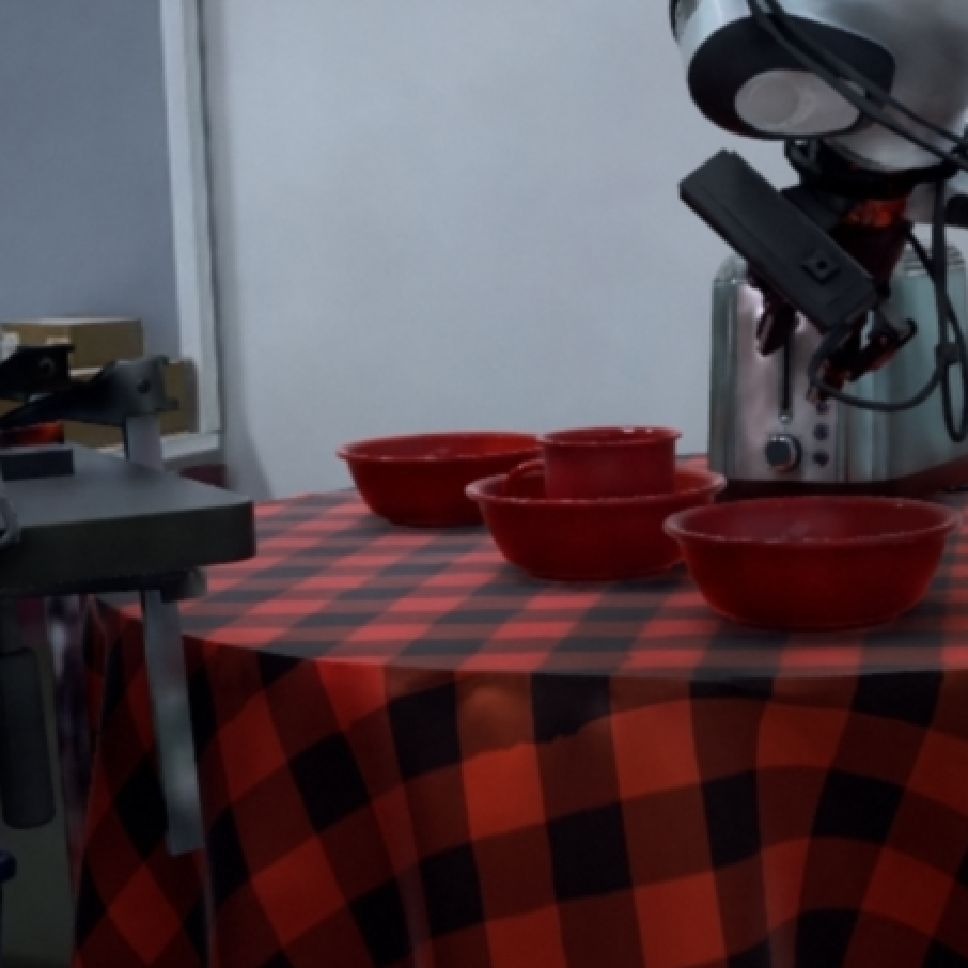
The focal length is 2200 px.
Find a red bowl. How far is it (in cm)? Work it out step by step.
Pixel: (778, 590)
Edge pixels: (685, 564), (940, 564)
Size in the image = 940 - 685 = 255 px
Real size ≈ 13.6 cm
Depth = focal length · real size / size in the image = 2200 · 13.6 / 255 = 117.3 cm
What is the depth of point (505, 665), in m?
1.117
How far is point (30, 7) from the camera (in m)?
2.357
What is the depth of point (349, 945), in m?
1.179
